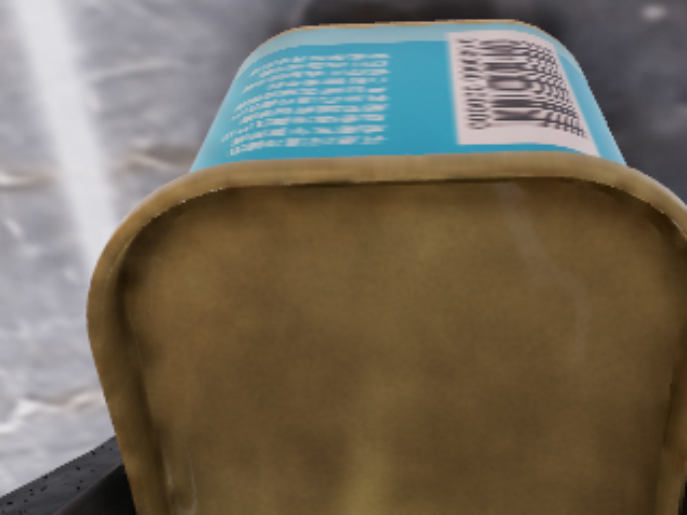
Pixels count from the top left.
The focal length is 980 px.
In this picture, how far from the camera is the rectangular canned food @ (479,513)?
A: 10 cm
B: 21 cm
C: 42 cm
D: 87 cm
A
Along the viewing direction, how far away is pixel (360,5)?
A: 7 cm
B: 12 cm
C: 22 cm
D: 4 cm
B
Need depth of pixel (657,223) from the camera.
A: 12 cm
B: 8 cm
B
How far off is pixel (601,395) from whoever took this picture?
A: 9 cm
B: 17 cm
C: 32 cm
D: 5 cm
A
